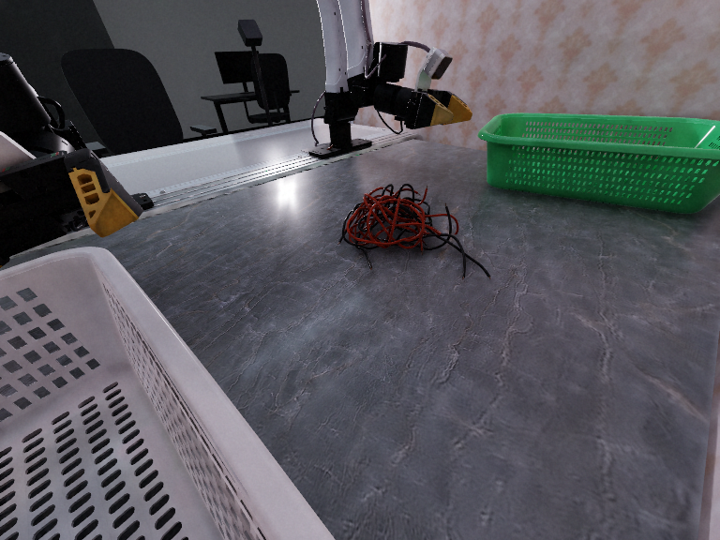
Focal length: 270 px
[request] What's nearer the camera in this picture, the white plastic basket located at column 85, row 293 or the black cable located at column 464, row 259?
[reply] The white plastic basket.
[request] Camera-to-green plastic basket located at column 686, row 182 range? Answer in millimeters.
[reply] About 387 millimeters.
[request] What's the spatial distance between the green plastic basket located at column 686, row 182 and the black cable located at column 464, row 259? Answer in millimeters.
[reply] About 355 millimeters.
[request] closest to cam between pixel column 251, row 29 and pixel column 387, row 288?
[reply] Pixel column 387, row 288.
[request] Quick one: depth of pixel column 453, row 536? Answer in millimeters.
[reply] About 150 millimeters.
